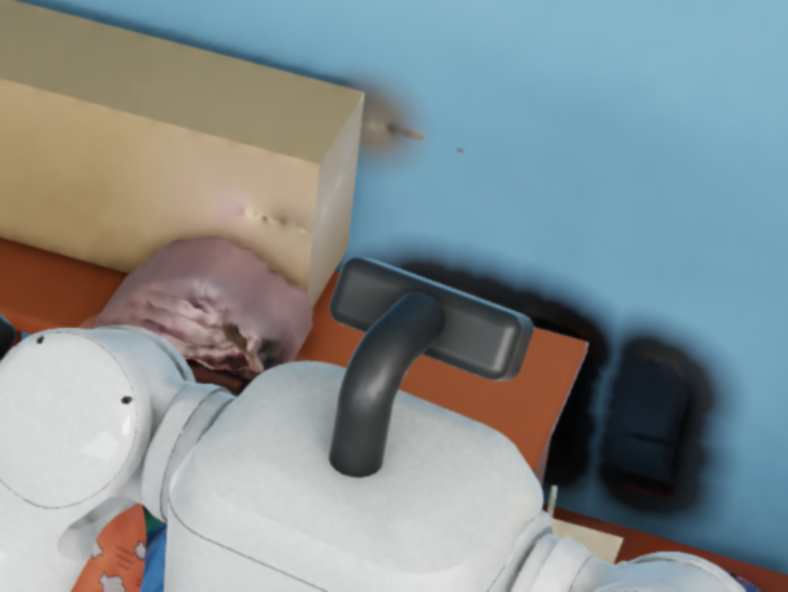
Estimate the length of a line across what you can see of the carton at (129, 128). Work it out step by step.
Real size ~ 22.1 cm
Edges: (94, 264), (153, 36)
Size in the image = sqrt((153 - 94)**2 + (264 - 36)**2) = 236 px
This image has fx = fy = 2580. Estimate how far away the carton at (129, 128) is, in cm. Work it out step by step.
Distance = focal length * real size / size in the image = 2580 * 22.1 / 236 = 241.6 cm
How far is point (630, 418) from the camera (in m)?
2.55
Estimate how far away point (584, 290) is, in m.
2.48
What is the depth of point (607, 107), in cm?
235.0
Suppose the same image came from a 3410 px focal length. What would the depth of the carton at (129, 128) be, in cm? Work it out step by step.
Distance = focal length * real size / size in the image = 3410 * 22.1 / 236 = 319.3 cm
